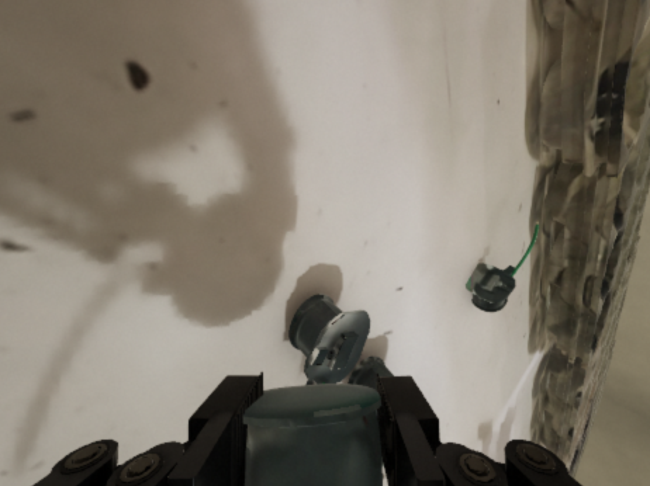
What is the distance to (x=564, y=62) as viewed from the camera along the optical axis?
0.672 ft

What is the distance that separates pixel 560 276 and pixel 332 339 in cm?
44.5

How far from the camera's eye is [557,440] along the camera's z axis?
0.58 m

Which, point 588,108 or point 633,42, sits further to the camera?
point 588,108

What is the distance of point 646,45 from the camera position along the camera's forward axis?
215 mm

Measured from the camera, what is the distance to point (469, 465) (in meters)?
0.04

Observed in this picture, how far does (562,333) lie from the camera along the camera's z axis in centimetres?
42.2

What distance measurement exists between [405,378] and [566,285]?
1.544 ft

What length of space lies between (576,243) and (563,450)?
607 mm

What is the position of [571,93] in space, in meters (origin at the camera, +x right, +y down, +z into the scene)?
(0.234, -0.142, 0.213)

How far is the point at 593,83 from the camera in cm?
19.4

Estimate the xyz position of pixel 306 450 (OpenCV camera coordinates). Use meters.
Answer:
(-0.003, 0.039, 0.050)

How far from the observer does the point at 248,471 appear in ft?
0.17

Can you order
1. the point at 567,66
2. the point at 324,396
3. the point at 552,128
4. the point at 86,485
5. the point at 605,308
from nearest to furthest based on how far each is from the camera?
1. the point at 86,485
2. the point at 324,396
3. the point at 567,66
4. the point at 552,128
5. the point at 605,308

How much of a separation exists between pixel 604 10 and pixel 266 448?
1.108ft

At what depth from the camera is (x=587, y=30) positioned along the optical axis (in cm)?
18.5

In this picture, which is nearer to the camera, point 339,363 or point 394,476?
point 394,476

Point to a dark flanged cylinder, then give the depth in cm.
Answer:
[324,337], 10.5 cm
